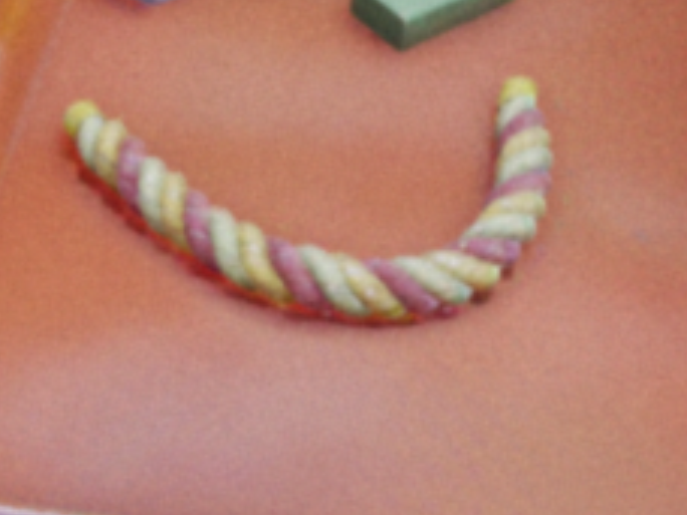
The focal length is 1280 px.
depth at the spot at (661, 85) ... 47 cm.
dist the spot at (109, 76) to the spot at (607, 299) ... 18 cm.
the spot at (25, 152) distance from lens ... 41 cm.
